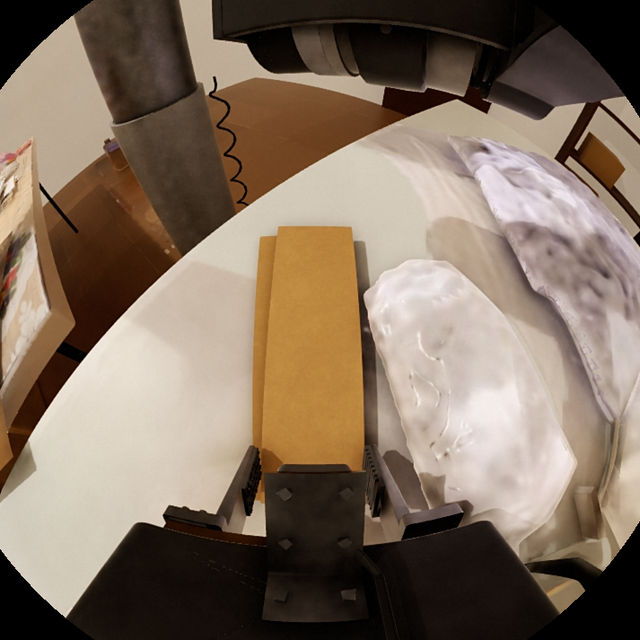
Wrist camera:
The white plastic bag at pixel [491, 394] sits 12.3 centimetres from the camera.
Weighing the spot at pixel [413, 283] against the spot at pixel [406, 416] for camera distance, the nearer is the spot at pixel [406, 416].
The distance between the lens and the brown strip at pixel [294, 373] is 17.0 centimetres.
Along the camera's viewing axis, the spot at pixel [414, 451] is 13.4 centimetres out.
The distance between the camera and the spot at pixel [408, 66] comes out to 7.5 centimetres.
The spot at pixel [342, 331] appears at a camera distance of 18.2 centimetres.
